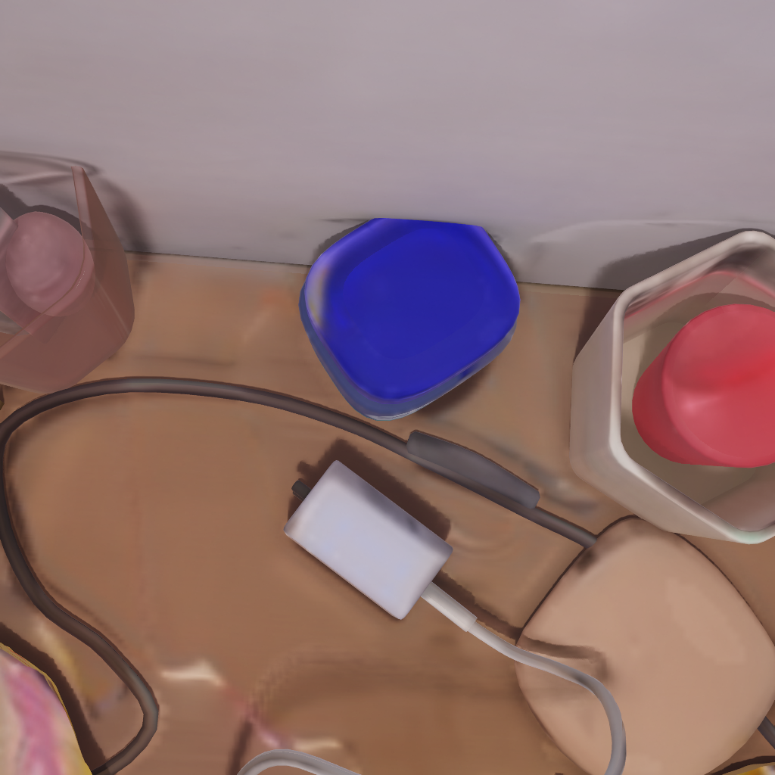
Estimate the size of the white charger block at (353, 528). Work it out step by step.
Actual size ≈ 5.3 cm
Edges: (293, 484), (428, 585)
Size in the image = √((428 − 293)² + (585 − 484)²) = 169 px
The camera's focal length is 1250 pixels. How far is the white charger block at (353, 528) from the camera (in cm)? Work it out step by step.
Distance = focal length × actual size / size in the image = 1250 × 5.3 / 169 = 39.2 cm
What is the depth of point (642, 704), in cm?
41.3
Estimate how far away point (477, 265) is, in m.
0.372
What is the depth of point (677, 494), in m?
0.340
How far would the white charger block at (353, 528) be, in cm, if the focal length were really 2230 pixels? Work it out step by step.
Distance = focal length × actual size / size in the image = 2230 × 5.3 / 169 = 69.9 cm
